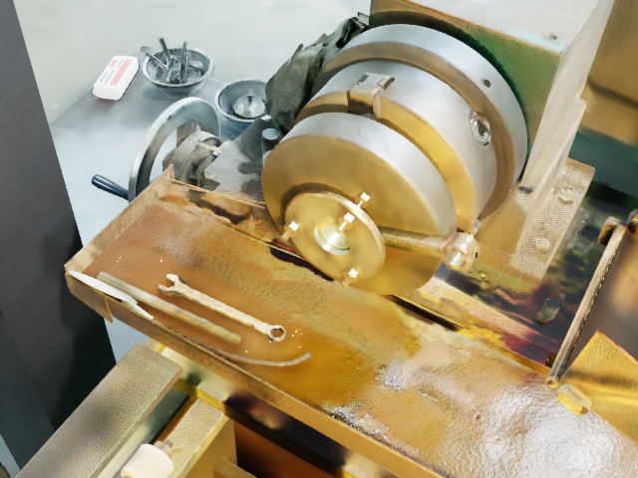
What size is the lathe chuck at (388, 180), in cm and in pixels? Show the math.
Actual size ≈ 19.2 cm
Edges: (328, 275), (473, 49)
Size in the image = sqrt((473 - 328)^2 + (275 - 49)^2) = 269 px
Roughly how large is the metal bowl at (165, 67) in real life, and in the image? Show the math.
Actual size ≈ 17.0 cm
Edges: (146, 52), (204, 83)
Size in the image = sqrt((204 - 146)^2 + (83 - 52)^2) = 66 px
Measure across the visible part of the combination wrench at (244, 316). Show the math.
Actual size ≈ 11.6 cm
Edges: (173, 285), (286, 335)
Size in the image = sqrt((286 - 173)^2 + (335 - 285)^2) = 124 px
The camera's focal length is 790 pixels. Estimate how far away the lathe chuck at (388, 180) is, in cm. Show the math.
Distance from the camera = focal length * actual size / size in the image = 790 * 19.2 / 269 = 56.4 cm
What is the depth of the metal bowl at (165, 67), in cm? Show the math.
Distance from the camera = focal length * actual size / size in the image = 790 * 17.0 / 66 = 203.5 cm
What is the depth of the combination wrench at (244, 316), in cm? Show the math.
Distance from the camera = focal length * actual size / size in the image = 790 * 11.6 / 124 = 73.9 cm
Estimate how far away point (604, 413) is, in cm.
47.4
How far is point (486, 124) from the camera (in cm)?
56.8
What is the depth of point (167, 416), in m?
0.714
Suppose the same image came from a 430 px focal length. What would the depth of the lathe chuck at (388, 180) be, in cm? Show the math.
Distance from the camera = focal length * actual size / size in the image = 430 * 19.2 / 269 = 30.7 cm
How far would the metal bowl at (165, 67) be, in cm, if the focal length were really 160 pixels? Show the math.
Distance from the camera = focal length * actual size / size in the image = 160 * 17.0 / 66 = 41.2 cm
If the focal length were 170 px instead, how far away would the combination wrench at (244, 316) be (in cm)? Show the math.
Distance from the camera = focal length * actual size / size in the image = 170 * 11.6 / 124 = 15.9 cm
